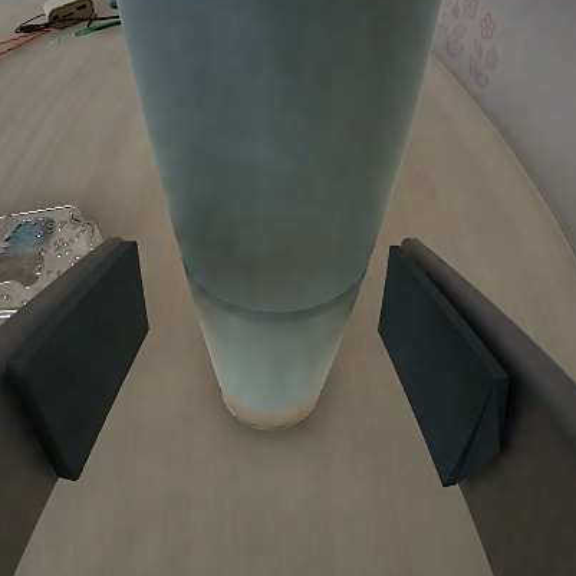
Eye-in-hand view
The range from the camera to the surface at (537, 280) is 16 centimetres.
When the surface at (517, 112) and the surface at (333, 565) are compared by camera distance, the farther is the surface at (517, 112).
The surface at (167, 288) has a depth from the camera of 15 centimetres.
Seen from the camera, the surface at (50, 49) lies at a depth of 30 centimetres.
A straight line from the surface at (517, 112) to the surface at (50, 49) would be 45 centimetres long.
